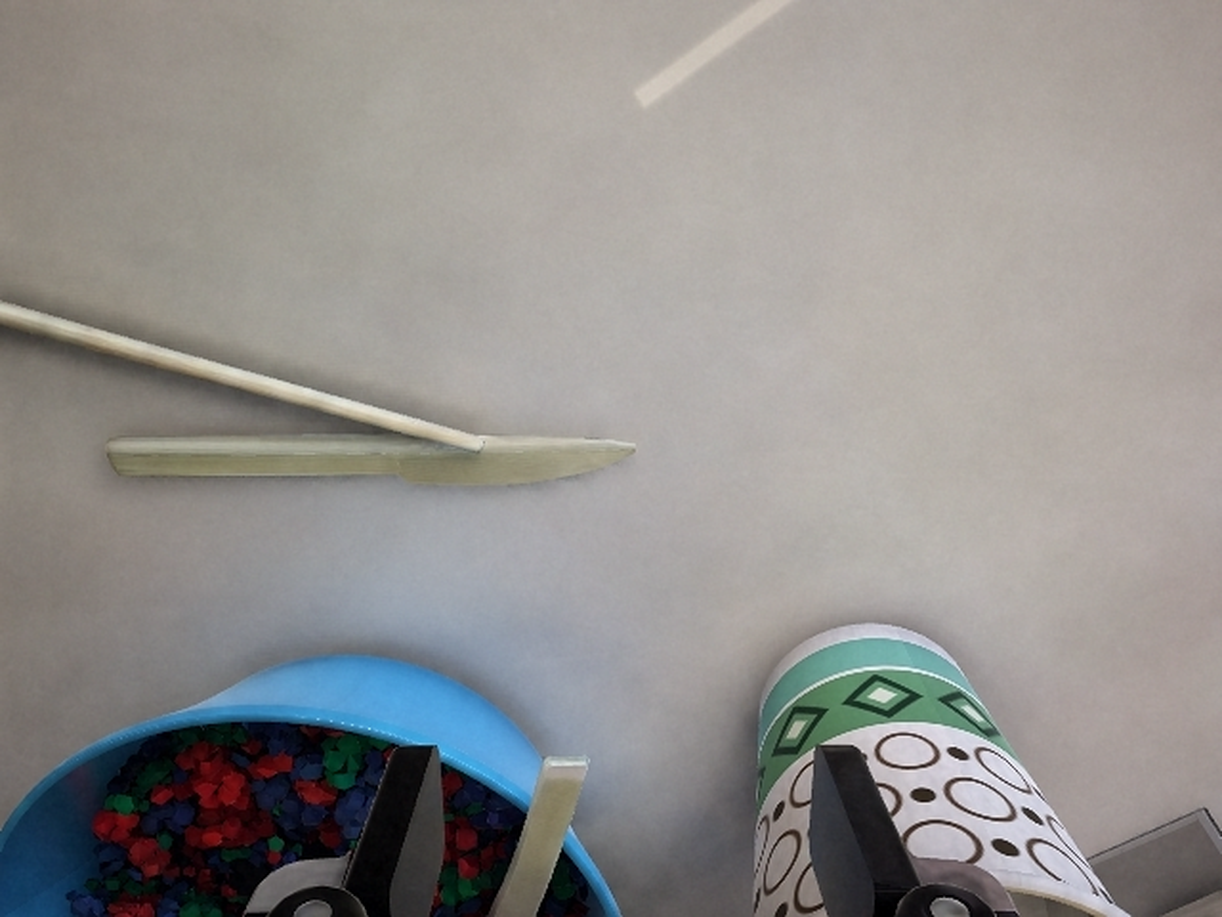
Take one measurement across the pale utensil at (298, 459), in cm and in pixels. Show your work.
True size ≈ 14.2 cm
Opposite edges: (109, 459), (620, 459)
Apparent size = 620 - 109 = 511 px
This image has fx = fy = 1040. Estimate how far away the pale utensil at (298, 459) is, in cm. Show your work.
Distance = focal length * true size / apparent size = 1040 * 14.2 / 511 = 28.9 cm
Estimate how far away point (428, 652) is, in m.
0.31
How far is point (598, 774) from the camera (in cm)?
32.5
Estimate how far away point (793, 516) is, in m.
0.29
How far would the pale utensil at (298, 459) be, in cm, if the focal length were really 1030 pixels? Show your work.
Distance = focal length * true size / apparent size = 1030 * 14.2 / 511 = 28.6 cm
